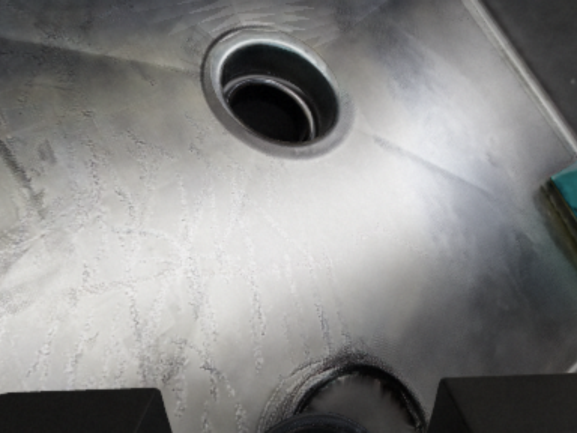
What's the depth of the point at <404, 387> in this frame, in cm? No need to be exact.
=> 25 centimeters from the camera.
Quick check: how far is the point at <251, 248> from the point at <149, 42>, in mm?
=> Estimated: 153 millimeters.
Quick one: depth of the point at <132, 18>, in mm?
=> The camera is 300 millimeters from the point at <132, 18>.
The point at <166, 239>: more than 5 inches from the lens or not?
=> yes
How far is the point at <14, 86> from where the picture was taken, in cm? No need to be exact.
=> 25 centimeters or so.
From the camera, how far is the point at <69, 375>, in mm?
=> Its depth is about 206 millimeters.
